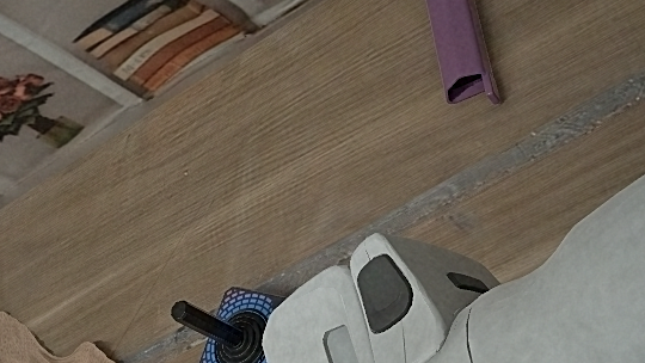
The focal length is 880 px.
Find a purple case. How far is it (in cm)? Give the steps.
Location: (467, 67)
Edges: (434, 45), (482, 33)
Size in pixels = sqrt((482 - 434)^2 + (45 - 33)^2) = 49 px
Actual size ≈ 3.7 cm
Distance = focal length * actual size / size in pixels = 880 * 3.7 / 49 = 66.4 cm
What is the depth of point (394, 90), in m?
0.718
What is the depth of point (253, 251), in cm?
73.1
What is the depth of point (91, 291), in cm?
82.2
